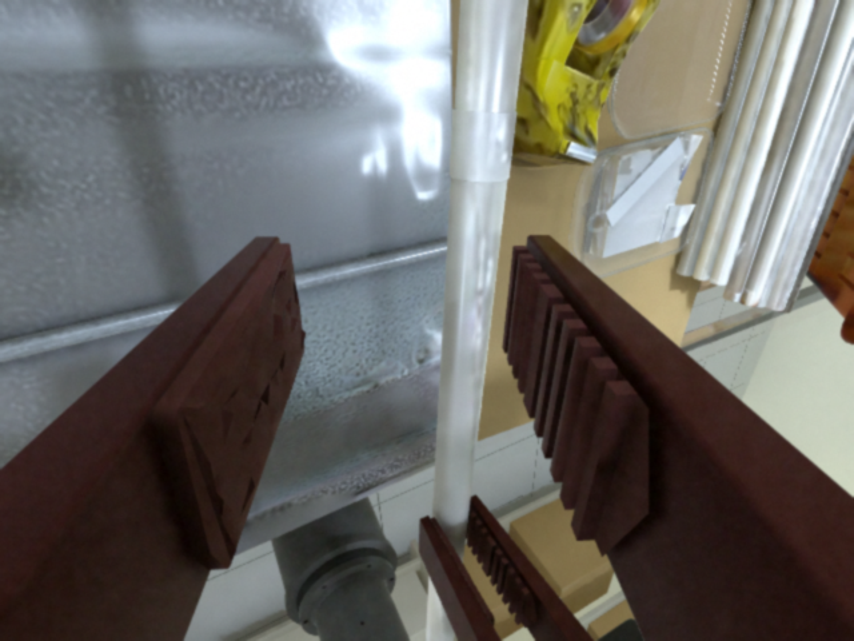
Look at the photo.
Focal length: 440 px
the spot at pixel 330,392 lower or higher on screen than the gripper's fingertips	lower
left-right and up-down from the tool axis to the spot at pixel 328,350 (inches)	left 2.1, then down 5.0
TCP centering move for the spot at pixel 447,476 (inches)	right 0.5, then down 3.7
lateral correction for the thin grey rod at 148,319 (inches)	left 5.2
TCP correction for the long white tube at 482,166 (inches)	right 0.8, then up 0.6
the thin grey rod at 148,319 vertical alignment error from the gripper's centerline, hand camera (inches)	down 3.0
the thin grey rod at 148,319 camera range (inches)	9.1
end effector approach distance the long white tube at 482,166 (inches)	1.6
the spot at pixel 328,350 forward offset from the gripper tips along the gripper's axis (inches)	7.3
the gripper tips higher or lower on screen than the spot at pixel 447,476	higher
